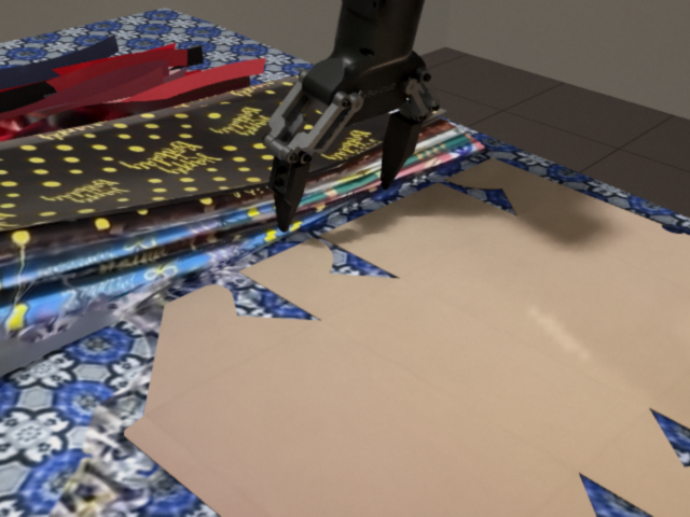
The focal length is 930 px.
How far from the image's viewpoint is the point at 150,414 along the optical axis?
0.466 metres

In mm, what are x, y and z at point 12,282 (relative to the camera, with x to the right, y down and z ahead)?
(-170, 12, 476)

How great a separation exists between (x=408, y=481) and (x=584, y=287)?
222mm

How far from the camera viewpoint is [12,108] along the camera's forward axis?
2.402ft

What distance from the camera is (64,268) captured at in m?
0.499

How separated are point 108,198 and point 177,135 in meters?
0.155

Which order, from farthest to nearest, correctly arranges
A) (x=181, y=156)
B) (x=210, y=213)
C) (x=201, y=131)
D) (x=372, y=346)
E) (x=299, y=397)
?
(x=201, y=131), (x=181, y=156), (x=210, y=213), (x=372, y=346), (x=299, y=397)

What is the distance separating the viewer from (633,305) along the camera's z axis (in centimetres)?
58.3

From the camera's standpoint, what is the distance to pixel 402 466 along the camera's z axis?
0.444 m

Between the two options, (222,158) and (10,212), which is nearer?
(10,212)

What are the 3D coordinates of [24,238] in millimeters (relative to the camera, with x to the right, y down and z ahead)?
(-166, -10, 482)

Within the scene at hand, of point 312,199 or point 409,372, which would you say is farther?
point 312,199

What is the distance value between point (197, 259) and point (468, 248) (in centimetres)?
18.4

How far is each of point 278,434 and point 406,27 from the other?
0.255 meters

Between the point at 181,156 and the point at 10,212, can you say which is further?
the point at 181,156

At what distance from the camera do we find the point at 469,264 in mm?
615

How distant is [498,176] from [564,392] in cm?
27.3

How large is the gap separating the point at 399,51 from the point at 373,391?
210mm

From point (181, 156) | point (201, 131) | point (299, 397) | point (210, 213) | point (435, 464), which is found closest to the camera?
point (435, 464)

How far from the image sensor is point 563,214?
27.01 inches

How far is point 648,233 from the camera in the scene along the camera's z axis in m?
0.669

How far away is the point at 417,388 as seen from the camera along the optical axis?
0.497 m

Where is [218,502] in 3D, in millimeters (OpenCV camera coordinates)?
(-57, 109, 417)
